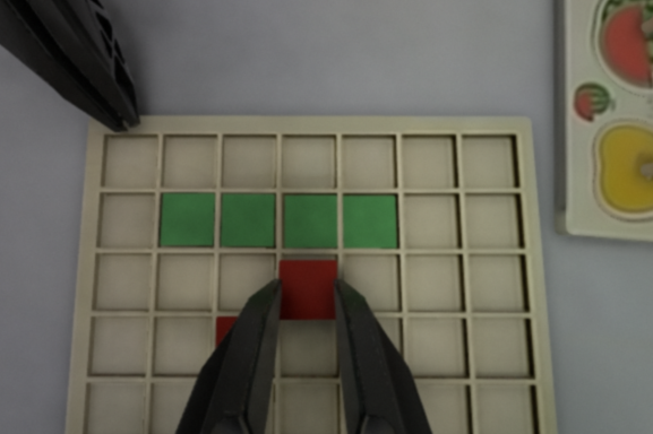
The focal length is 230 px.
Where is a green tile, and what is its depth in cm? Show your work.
Pixel: (306, 225)
Edge pixels: (311, 195), (311, 247)
Apparent size = 247 - 195 = 52 px
True size ≈ 2.4 cm
Depth = focal length × true size / apparent size = 230 × 2.4 / 52 = 10.6 cm
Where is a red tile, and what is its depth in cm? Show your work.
Pixel: (316, 293)
Edge pixels: (307, 259), (307, 319)
Apparent size = 319 - 259 = 60 px
True size ≈ 2.5 cm
Depth = focal length × true size / apparent size = 230 × 2.5 / 60 = 9.6 cm
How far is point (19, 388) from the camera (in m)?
0.109
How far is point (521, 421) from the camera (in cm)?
10.4
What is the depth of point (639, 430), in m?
0.107
